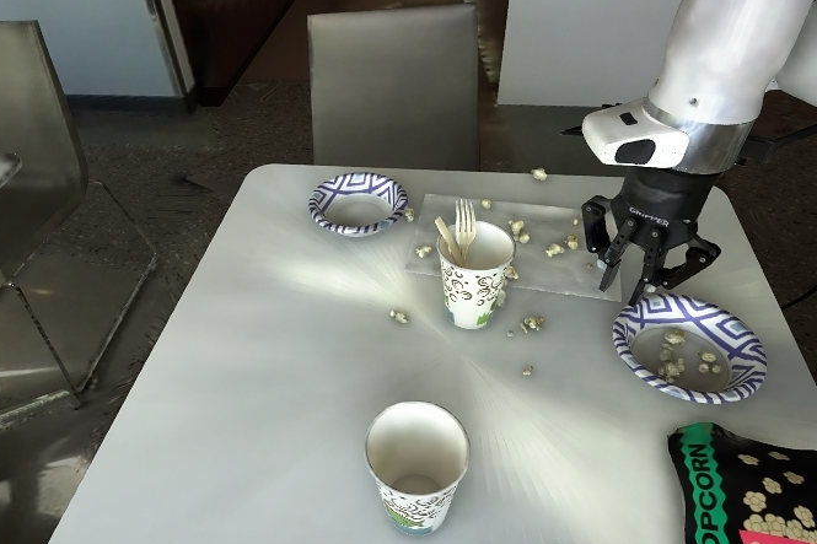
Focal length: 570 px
The empty blue patterned bowl located at (350, 203) — how wide is it in reality in centimeters? The empty blue patterned bowl located at (350, 203) is approximately 14.9cm in width.
So how far away from us is the empty blue patterned bowl located at (350, 203) in this picture in centimeters? The image puts the empty blue patterned bowl located at (350, 203) at a depth of 91.5cm.
Estimate the distance between the camera and the paper cup located at (478, 306). I need it in centimeters. The paper cup located at (478, 306) appears at a camera distance of 67.2cm.
